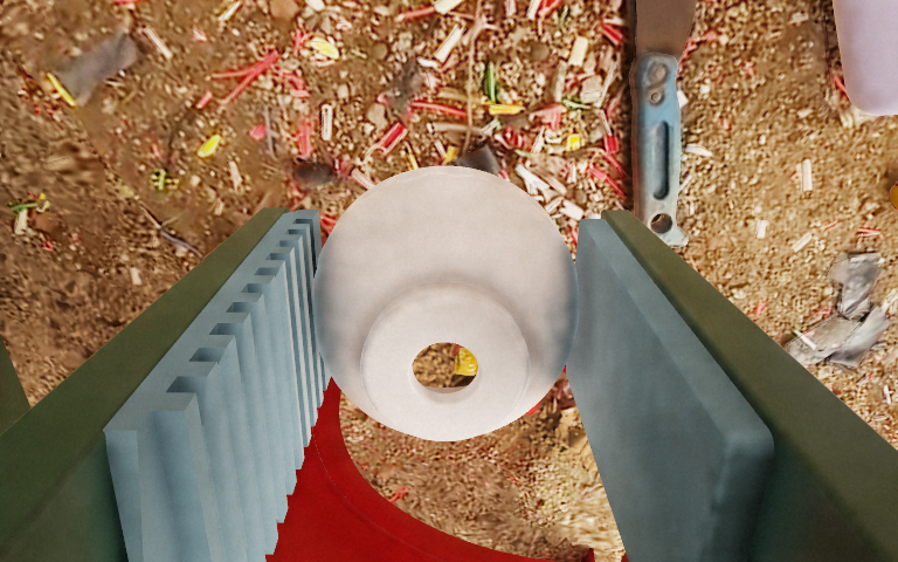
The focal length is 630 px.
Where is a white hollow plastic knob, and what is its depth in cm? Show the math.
Position in the image: (463, 278)
Endpoints: (446, 166), (446, 441)
Span in pixels = 441 − 166 = 275 px
Actual span ≈ 3.2 cm
Distance from the camera = focal length × actual span ÷ span in pixels = 630 × 3.2 ÷ 275 = 7.3 cm
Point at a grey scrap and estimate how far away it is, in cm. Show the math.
Position in the image: (835, 340)
Endpoints: (826, 356), (880, 258)
Span in pixels = √((880 − 826)² + (356 − 258)²) = 112 px
Actual span ≈ 6.9 cm
Distance from the camera = focal length × actual span ÷ span in pixels = 630 × 6.9 ÷ 112 = 38.8 cm
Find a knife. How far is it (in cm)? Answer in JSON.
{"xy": [655, 82], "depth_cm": 32.8}
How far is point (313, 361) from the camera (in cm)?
7.9
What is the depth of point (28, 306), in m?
0.39
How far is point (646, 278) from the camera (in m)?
0.06
